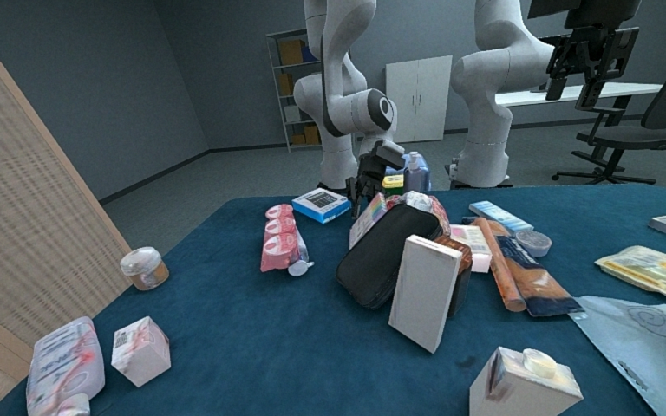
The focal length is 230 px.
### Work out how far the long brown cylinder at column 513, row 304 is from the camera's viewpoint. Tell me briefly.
It's roughly 368 millimeters from the lens.

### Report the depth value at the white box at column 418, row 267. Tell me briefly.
348 millimeters.

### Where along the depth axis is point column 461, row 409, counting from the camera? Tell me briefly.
286 millimeters, roughly.

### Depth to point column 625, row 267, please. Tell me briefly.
421 millimeters or so.

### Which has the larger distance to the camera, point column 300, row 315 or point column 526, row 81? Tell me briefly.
Probably point column 526, row 81.

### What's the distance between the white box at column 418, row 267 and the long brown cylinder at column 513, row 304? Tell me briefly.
Close to 173 millimeters.

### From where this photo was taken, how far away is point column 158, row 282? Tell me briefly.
538 millimeters or so.

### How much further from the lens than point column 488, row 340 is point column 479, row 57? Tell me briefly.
275 millimeters more distance.

